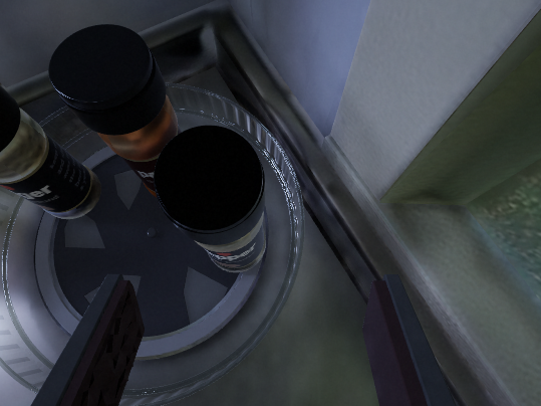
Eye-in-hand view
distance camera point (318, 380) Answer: 22.3 cm
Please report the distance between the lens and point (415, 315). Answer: 7.8 cm
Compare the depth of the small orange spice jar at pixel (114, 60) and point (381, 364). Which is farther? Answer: The small orange spice jar at pixel (114, 60)
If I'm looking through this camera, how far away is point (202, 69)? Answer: 29.6 cm
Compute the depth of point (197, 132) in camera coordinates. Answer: 13.7 cm
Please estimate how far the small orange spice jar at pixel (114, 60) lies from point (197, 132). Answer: 4.6 cm
